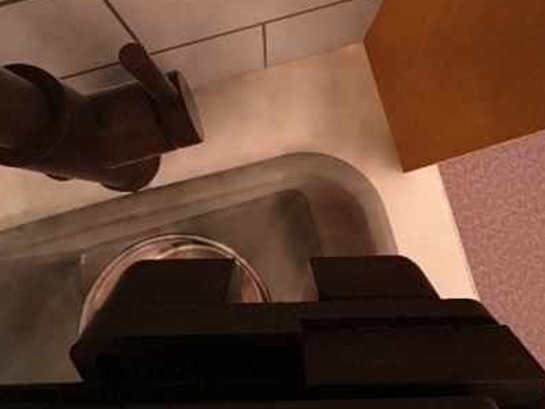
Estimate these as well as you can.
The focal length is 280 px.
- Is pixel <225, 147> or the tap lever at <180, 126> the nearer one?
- The tap lever at <180, 126> is nearer the lens.
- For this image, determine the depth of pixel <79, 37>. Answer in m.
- Maybe 0.099 m.
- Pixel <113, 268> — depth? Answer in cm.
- It's about 14.5 cm away.
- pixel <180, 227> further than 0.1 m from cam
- yes
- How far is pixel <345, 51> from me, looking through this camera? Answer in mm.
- 154 mm from the camera.
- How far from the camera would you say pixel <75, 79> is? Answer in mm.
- I'd estimate 120 mm.
